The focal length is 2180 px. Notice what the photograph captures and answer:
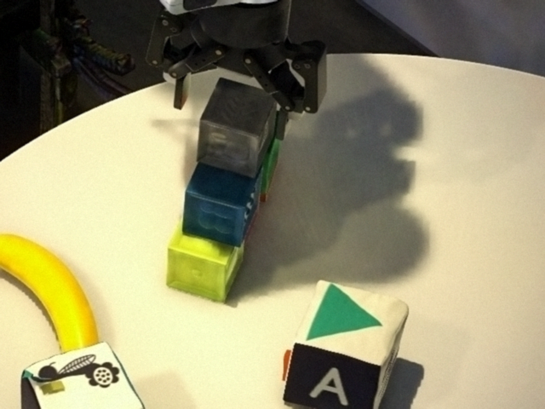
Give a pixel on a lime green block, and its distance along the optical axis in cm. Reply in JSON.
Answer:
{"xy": [197, 267], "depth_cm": 189.7}

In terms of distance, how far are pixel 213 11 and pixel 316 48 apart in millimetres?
97

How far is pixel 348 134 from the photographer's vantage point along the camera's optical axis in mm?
2064

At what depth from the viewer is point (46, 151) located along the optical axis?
79.63 inches

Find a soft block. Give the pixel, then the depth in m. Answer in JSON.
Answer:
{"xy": [335, 333], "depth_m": 1.799}

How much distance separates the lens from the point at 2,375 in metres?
1.849

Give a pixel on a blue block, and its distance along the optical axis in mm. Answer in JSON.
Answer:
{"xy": [217, 208], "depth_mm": 1865}

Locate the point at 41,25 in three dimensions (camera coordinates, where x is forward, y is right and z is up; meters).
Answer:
(2.143, -0.227, 0.175)

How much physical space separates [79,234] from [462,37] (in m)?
1.276

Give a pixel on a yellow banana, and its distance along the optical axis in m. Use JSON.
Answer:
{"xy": [38, 268], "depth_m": 1.884}

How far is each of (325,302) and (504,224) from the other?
0.255m

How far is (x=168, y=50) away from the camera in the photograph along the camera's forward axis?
1835 millimetres

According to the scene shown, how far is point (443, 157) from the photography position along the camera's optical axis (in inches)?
80.84

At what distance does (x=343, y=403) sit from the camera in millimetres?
1826

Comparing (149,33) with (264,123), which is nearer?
(264,123)

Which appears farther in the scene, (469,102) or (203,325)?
(469,102)

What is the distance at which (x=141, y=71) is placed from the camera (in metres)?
3.142

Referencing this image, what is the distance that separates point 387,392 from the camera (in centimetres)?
186.6

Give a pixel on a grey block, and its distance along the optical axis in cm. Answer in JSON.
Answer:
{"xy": [235, 118], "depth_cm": 185.0}

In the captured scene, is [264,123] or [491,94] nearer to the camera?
[264,123]

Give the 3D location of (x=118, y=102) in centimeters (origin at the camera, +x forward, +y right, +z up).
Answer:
(207.0, -14.6, 9.7)

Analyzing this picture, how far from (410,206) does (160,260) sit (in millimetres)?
241
